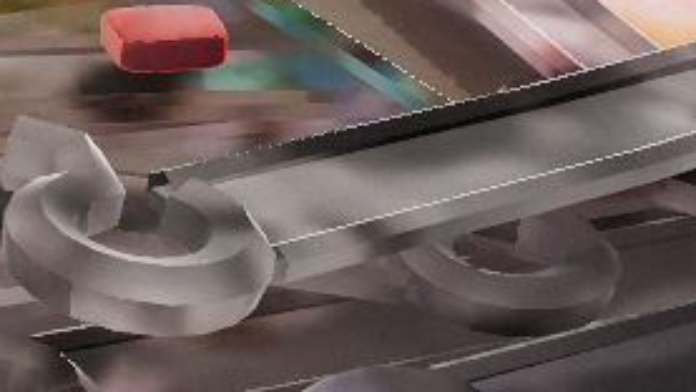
<question>What's the depth to the small red block seen at 177,36?
(A) 20.7 cm (B) 29.2 cm</question>
<answer>(B)</answer>
<question>how far the small red block seen at 177,36 from the surface at 129,363
(A) 10.7 cm (B) 5.3 cm</question>
<answer>(B)</answer>
<question>Distance of the surface at 199,38 from the lens?
(A) 60.6 cm (B) 29.3 cm</question>
<answer>(B)</answer>
<question>i need the depth for the long grey bar seen at 295,184
(A) 11.9 cm (B) 23.2 cm</question>
<answer>(B)</answer>
<question>Estimate the camera's range to the surface at 533,285.
(A) 14.1 cm (B) 25.2 cm (C) 7.9 cm</question>
<answer>(B)</answer>
